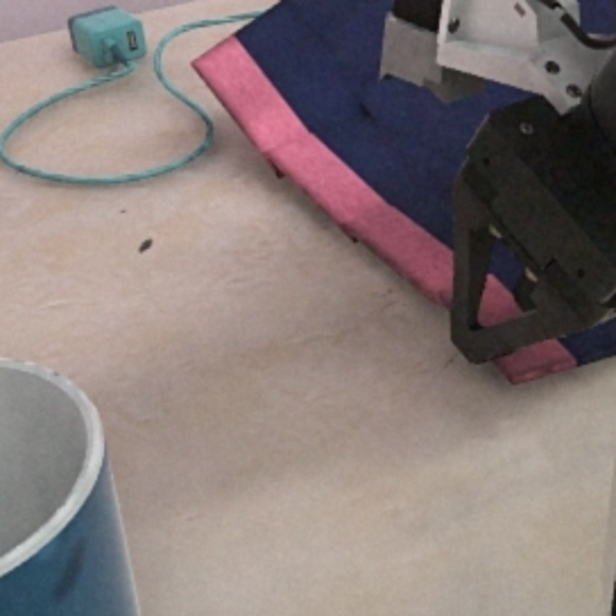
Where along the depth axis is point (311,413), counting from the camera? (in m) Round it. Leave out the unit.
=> 0.39
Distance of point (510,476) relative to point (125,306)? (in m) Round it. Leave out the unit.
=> 0.20
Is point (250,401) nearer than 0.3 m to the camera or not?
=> no
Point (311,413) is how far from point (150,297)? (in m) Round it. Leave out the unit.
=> 0.12
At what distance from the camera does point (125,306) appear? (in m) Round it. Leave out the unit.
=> 0.46
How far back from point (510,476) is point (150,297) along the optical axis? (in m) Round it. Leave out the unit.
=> 0.12
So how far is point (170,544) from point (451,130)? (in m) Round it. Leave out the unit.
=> 0.29
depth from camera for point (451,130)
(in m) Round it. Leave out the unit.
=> 0.53
